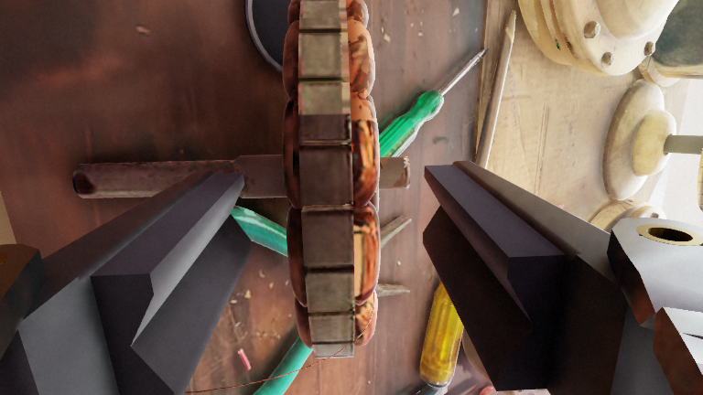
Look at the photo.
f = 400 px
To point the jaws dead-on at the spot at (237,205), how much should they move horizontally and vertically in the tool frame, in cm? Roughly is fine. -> Go 5 cm left and 3 cm down.
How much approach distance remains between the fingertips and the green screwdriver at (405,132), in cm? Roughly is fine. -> 13 cm.
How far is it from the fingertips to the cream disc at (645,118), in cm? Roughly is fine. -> Close to 44 cm.
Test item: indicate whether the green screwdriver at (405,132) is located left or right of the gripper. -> It's right for the green screwdriver at (405,132).
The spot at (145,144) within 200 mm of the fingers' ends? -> yes
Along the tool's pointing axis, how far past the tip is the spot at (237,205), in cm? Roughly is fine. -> 9 cm ahead.
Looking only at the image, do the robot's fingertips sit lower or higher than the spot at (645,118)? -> The robot's fingertips are lower in the image.
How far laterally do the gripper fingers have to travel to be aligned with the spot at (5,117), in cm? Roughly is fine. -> My estimate is 11 cm left.
